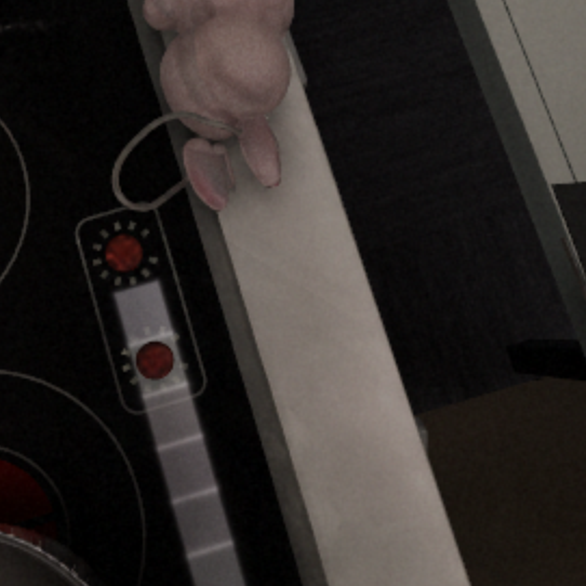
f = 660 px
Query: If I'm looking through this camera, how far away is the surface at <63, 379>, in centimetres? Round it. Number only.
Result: 21
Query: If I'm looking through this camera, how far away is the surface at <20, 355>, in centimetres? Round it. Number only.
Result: 21
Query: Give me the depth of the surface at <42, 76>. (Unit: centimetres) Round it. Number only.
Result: 21
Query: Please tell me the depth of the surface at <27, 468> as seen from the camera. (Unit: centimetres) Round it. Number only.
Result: 20
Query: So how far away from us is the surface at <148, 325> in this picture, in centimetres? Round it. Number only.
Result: 21
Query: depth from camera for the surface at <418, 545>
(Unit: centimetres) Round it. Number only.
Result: 23
